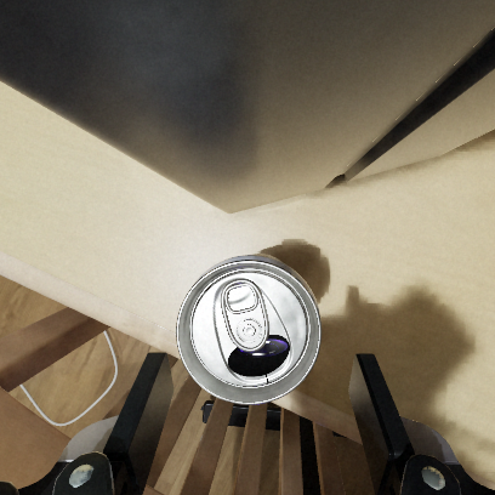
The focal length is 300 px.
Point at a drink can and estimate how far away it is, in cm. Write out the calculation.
Location: (256, 343)
Opposite edges: (248, 254), (248, 404)
Apparent span = 404 - 254 = 150 px
Actual span ≈ 5.6 cm
Distance = focal length · actual span / apparent span = 300 · 5.6 / 150 = 11.2 cm
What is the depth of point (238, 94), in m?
0.06
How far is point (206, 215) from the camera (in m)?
0.26
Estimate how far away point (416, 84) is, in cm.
8.3
